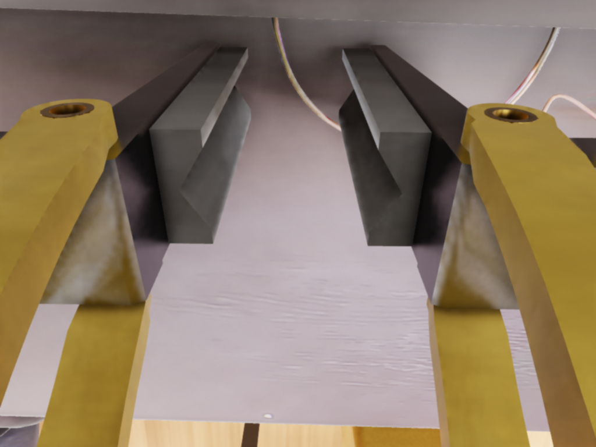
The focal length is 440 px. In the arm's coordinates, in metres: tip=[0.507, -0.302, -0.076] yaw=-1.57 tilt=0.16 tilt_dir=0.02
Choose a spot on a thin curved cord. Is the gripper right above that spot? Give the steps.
Thin curved cord: pixel (275, 21)
Where the gripper would land: (295, 82)
Error right in the picture ≈ -0.006 m
Error up in the picture ≈ 0.016 m
Picture right, in the arm's axes = (cos(yaw), sin(yaw)) = (cos(-1.57), sin(-1.57)) = (0.001, -1.000)
Picture up, in the arm's axes = (-sin(yaw), cos(yaw)) = (1.000, 0.001)
Move = error right × picture right + error up × picture up = -0.006 × (0.001, -1.000) + 0.016 × (1.000, 0.001) = (0.016, 0.006) m
New position = tip + move = (0.507, -0.302) + (0.016, 0.006) = (0.523, -0.296) m
Distance to move = √(0.016² + 0.006²) = 0.017 m
Lined up (within 0.02 m)? 0.017 < 0.02, so yes
